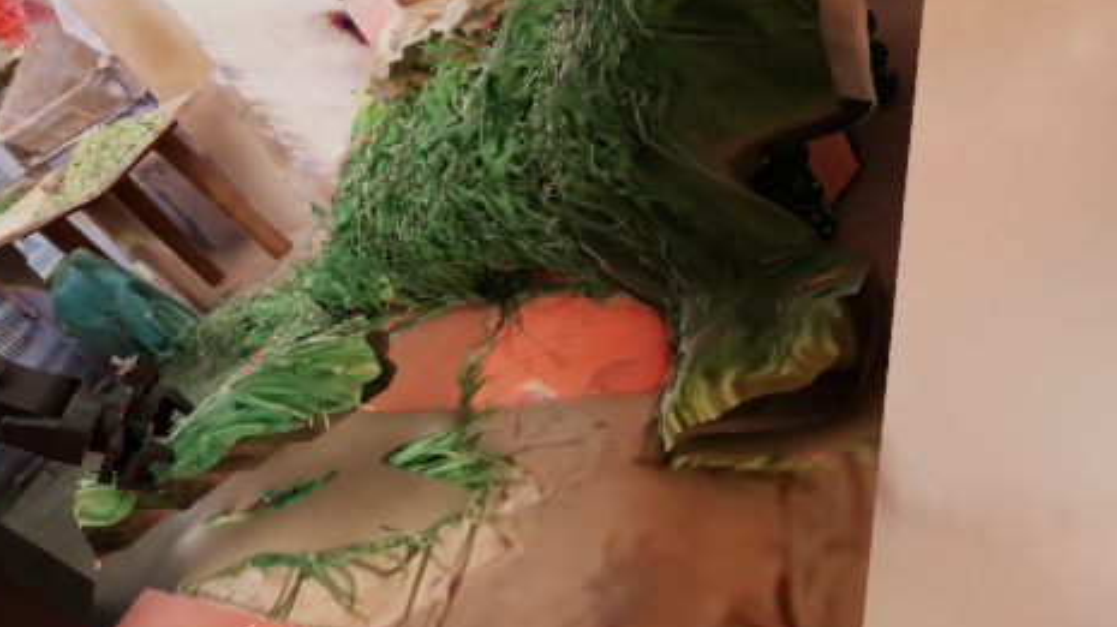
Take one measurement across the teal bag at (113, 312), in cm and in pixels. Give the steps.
Real size ≈ 16.4 cm
Opposite edges: (97, 347), (133, 271)
Size in pixels = √((133 − 97)² + (347 − 271)²) = 84 px
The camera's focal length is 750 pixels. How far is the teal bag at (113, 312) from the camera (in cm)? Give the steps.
Depth = focal length × real size / size in pixels = 750 × 16.4 / 84 = 146.4 cm
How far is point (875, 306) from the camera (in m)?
0.629
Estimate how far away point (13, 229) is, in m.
1.313
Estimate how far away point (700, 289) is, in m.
0.730
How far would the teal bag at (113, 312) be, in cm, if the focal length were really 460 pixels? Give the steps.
Depth = focal length × real size / size in pixels = 460 × 16.4 / 84 = 89.8 cm
